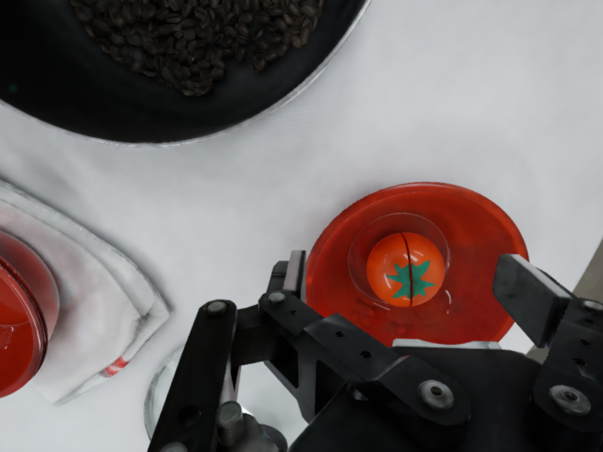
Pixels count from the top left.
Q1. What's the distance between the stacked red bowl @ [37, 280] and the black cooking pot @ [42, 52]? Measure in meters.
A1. 0.170 meters.

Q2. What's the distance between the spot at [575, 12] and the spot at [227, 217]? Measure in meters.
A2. 0.294 meters.

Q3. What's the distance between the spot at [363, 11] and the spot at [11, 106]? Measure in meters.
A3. 0.168 meters.

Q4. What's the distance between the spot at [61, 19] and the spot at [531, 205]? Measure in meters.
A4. 0.379 meters.

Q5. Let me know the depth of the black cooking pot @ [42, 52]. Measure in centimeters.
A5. 22.2 centimeters.

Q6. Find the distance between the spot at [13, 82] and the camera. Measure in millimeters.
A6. 183 millimeters.

